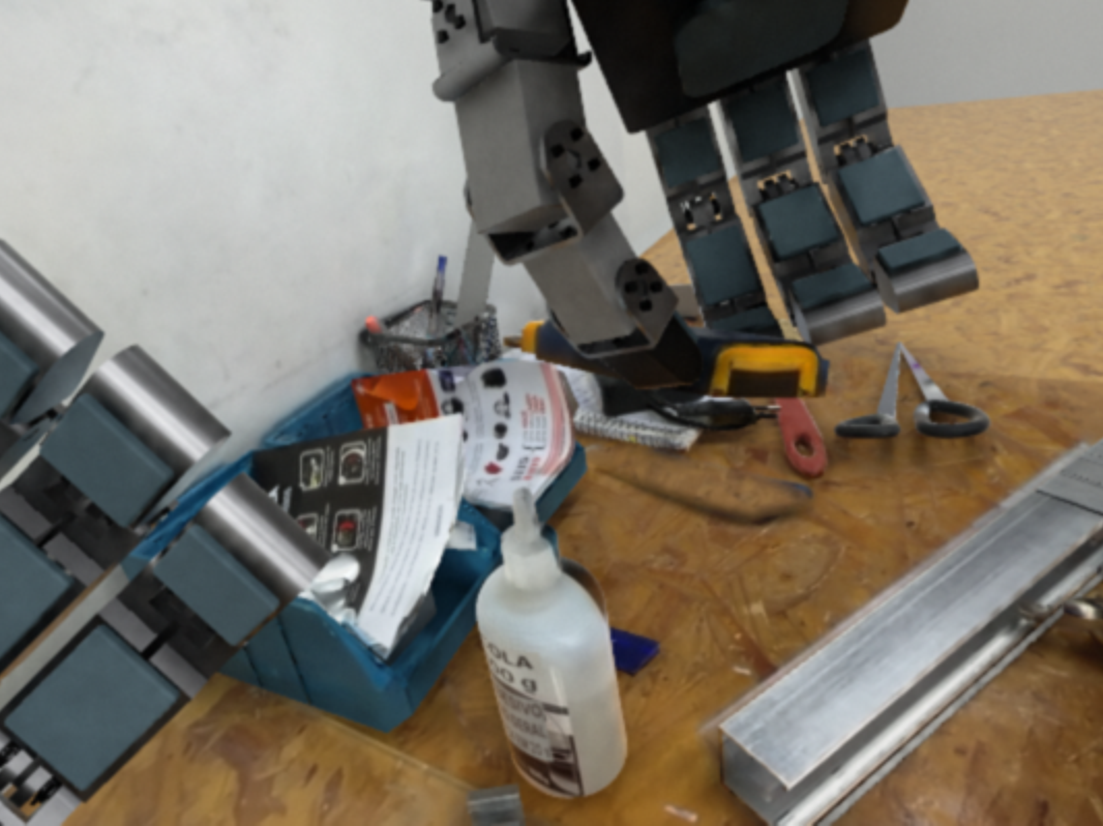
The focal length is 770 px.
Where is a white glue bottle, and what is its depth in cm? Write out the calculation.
Pixel: (570, 673)
Opposite edges: (494, 687), (614, 669)
Size in the image = √((614 − 494)² + (687 − 669)²) = 121 px
Actual size ≈ 4.6 cm
Depth = focal length × actual size ÷ size in the image = 770 × 4.6 ÷ 121 = 29.3 cm
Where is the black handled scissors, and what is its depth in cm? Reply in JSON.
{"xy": [973, 427], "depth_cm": 44.1}
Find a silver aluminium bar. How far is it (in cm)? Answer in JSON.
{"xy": [928, 636], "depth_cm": 31.1}
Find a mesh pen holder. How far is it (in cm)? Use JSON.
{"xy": [388, 365], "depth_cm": 55.5}
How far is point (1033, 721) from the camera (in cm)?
30.6
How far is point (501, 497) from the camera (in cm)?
42.0
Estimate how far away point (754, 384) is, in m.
0.260
